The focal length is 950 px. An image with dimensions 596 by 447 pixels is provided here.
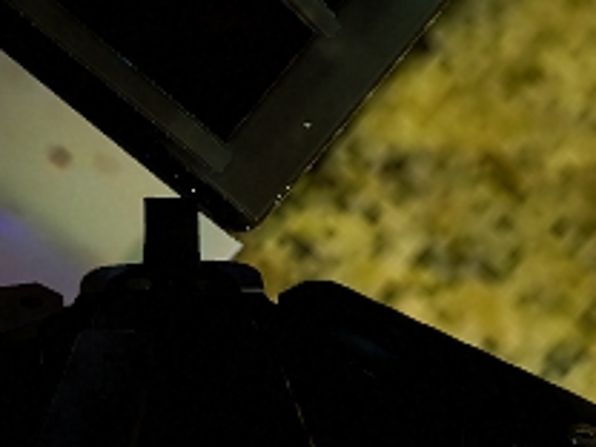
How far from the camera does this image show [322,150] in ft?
1.15

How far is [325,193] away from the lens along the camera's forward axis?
36.3 centimetres

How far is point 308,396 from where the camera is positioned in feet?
0.54

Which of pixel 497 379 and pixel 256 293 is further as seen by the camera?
pixel 256 293

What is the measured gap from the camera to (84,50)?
11.98 inches

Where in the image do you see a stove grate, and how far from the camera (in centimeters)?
(265, 133), 33.6 centimeters

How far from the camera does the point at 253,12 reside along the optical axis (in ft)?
1.18

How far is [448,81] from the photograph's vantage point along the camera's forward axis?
0.37 m

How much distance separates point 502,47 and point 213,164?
0.397 ft

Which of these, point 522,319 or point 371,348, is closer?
point 371,348

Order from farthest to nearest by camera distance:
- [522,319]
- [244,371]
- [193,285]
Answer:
[522,319]
[193,285]
[244,371]

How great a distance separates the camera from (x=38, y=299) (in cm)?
15.7

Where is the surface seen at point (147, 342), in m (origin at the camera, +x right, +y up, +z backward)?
(-0.022, -0.018, -0.141)

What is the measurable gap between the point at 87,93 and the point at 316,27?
0.08 metres

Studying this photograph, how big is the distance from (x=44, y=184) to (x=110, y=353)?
0.643 feet

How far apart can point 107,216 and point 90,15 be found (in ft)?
0.25

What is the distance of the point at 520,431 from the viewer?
0.444ft

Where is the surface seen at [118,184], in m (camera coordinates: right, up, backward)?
(-0.062, 0.013, -0.324)
